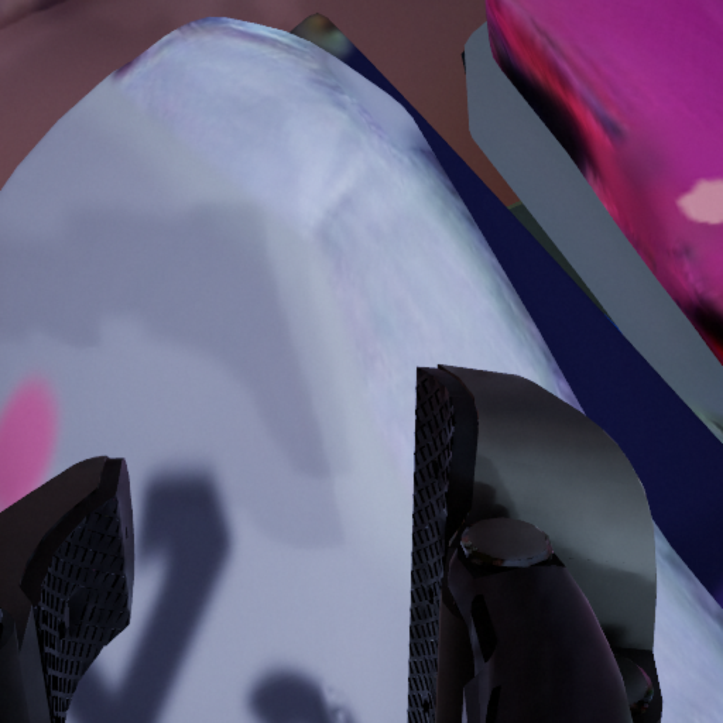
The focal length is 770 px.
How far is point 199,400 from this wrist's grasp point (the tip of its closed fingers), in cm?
6.1

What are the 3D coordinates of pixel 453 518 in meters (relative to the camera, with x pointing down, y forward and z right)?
(0.016, 0.077, 0.009)

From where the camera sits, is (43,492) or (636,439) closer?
(43,492)

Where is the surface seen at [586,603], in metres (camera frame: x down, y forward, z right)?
(0.019, 0.060, 0.018)

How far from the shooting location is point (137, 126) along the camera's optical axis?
201mm

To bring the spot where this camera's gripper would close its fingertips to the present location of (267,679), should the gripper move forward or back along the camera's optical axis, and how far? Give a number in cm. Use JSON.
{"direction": "forward", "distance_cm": 3.5}

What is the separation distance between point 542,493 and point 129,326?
13.0cm

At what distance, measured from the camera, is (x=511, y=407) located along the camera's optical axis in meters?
0.083

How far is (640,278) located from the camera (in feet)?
0.871

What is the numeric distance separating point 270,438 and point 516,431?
0.101 metres

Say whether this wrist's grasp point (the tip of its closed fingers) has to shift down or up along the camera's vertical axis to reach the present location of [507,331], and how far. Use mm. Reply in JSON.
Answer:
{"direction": "up", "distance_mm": 28}

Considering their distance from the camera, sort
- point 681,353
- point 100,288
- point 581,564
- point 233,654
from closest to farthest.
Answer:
point 581,564 < point 233,654 < point 100,288 < point 681,353

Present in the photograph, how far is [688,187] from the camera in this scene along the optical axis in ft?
0.621

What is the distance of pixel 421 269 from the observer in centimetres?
19.0

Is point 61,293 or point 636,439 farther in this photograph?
point 636,439

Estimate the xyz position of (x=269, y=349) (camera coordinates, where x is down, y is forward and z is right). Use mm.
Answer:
(-3, 182, -22)

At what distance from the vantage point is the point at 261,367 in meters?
0.180

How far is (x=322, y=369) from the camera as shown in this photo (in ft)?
0.583

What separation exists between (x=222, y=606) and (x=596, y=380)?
12.4 cm

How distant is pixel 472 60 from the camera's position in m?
0.292

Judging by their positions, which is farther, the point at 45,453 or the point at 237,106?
the point at 237,106

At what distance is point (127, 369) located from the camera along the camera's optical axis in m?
0.179

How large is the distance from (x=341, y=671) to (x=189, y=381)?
7.2cm

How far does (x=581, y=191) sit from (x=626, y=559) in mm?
219

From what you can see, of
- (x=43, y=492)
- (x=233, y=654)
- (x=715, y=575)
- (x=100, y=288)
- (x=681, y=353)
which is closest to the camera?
(x=43, y=492)

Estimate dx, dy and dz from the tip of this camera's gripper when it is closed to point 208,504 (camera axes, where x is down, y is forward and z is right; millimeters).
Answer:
(11, 46, -21)

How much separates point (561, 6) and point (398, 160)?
0.063 m
